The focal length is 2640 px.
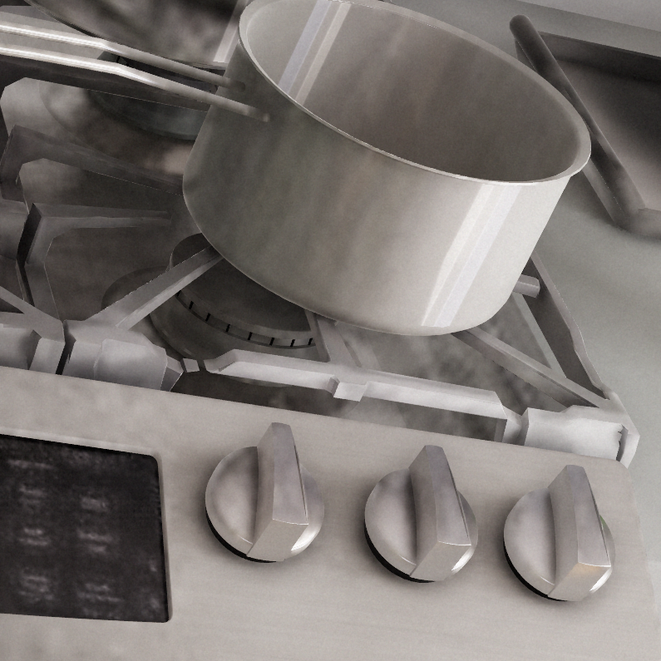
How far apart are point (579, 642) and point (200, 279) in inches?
10.67

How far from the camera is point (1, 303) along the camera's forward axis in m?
1.136

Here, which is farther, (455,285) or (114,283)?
(114,283)

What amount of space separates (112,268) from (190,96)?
0.220 metres

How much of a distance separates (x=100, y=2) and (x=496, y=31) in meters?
0.402

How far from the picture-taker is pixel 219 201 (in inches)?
47.98

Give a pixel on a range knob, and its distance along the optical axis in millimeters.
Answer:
(273, 482), 1081 millimeters

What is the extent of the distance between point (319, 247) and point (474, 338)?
0.105 metres

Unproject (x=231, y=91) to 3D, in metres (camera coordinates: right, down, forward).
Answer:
(-0.046, -0.110, 1.218)

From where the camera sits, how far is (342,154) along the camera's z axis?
117.2 centimetres

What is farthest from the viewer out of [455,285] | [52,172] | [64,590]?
[52,172]

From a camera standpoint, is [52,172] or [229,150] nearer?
[229,150]

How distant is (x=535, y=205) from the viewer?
1210 mm

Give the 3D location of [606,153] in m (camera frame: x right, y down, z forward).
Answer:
(0.157, -0.101, 1.502)

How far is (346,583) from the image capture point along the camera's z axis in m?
1.113

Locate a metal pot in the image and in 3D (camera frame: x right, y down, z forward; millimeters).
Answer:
[320, 145], at (-4, -82, 1175)

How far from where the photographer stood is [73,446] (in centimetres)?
110.3

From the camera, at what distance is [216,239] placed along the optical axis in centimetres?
122.2

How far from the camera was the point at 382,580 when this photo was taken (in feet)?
3.678
